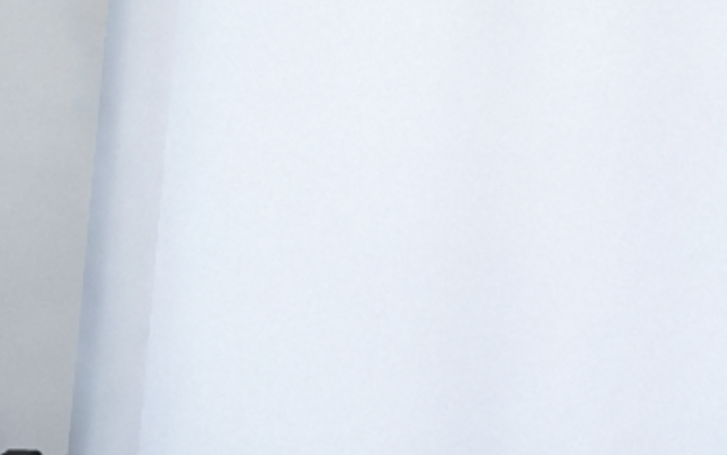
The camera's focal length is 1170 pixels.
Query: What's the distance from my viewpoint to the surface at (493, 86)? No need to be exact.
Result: Roughly 10 cm.
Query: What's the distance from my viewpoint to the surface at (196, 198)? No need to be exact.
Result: Roughly 10 cm.
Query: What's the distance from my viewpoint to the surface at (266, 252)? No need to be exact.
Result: Roughly 10 cm.
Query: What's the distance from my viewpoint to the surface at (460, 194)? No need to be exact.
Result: Roughly 10 cm.
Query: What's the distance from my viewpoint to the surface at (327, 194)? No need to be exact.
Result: Roughly 10 cm.
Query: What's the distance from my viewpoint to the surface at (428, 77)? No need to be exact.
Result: Roughly 10 cm.
